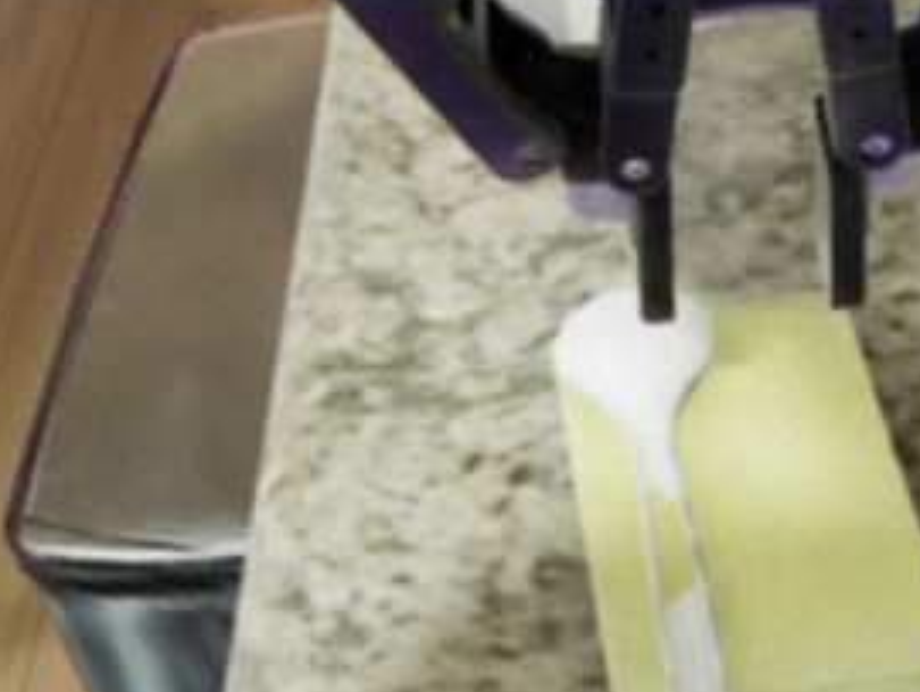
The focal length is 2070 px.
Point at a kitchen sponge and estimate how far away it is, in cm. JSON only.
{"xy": [856, 642], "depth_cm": 39.1}
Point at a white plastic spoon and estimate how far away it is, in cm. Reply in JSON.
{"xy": [591, 346], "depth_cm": 45.7}
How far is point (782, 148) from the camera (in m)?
0.554
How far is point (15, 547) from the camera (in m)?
0.972
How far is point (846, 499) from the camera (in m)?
0.421
